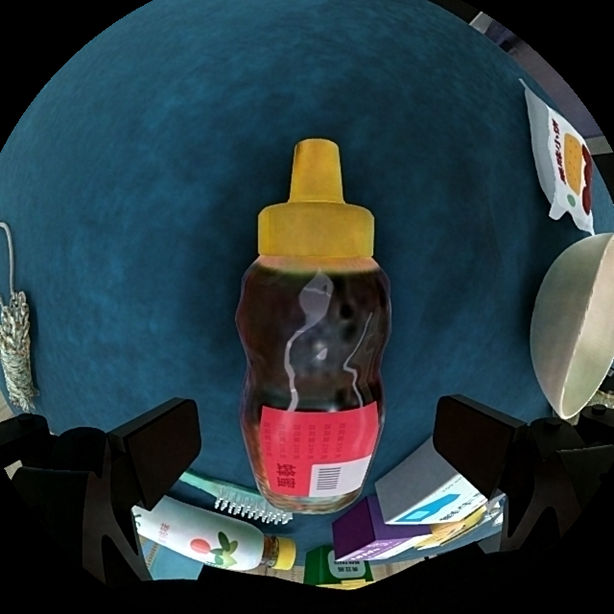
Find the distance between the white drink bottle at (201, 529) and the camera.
roughly 12.9 cm
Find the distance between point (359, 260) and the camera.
roughly 6.5 cm
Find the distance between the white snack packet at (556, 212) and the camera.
roughly 7.4 cm
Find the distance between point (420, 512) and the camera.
roughly 10.6 cm
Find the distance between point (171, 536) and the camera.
roughly 11.1 cm
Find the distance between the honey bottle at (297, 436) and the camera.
roughly 7.2 cm
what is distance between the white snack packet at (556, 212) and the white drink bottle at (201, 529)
roughly 35.1 cm
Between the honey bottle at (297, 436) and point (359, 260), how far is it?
roughly 6.0 cm
